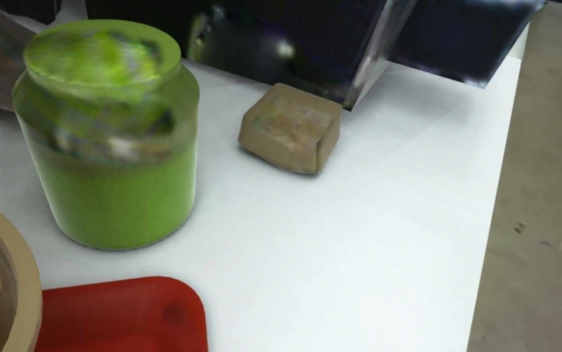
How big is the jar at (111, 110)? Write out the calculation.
Real size ≈ 14.2 cm
Edges: (78, 21), (159, 239)
Apparent size = √((159 − 78)² + (239 − 21)²) = 233 px
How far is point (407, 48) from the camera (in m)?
0.417
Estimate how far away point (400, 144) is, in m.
0.419
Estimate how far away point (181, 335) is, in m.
0.228
